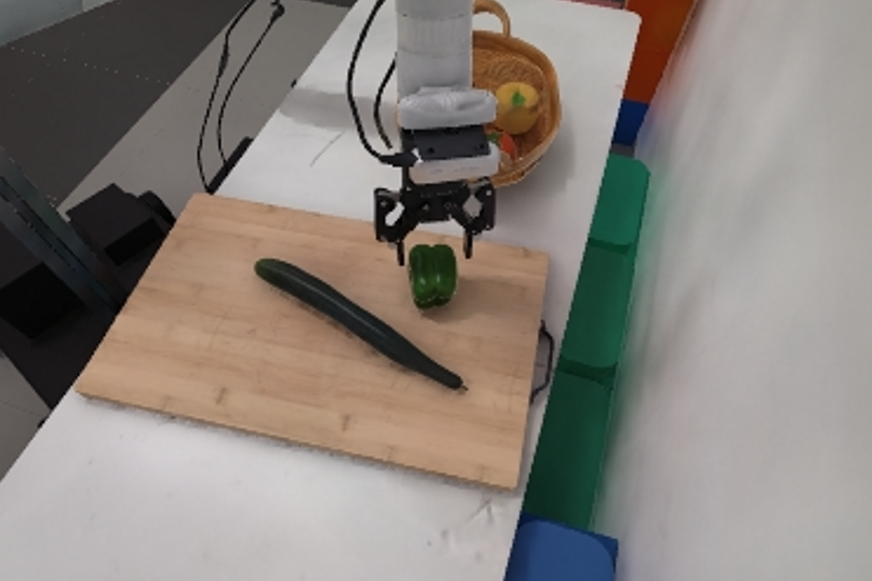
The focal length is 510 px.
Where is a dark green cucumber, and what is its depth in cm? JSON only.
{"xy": [304, 292], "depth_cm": 67.8}
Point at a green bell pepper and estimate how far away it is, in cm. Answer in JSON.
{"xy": [431, 262], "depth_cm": 67.1}
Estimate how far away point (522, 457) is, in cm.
62.7
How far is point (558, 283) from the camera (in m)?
0.755
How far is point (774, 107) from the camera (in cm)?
56.7
